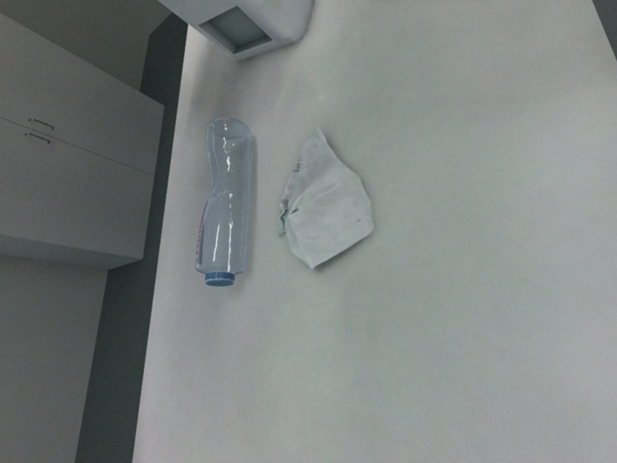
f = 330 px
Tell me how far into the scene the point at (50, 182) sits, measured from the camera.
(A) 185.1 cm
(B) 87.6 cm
A
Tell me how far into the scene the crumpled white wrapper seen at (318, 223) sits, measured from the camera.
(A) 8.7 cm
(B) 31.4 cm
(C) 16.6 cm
B
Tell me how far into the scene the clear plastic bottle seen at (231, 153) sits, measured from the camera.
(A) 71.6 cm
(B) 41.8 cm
B
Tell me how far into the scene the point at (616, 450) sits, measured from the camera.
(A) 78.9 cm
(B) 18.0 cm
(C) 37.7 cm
B
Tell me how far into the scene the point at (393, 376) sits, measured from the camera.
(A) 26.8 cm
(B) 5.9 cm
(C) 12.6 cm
A
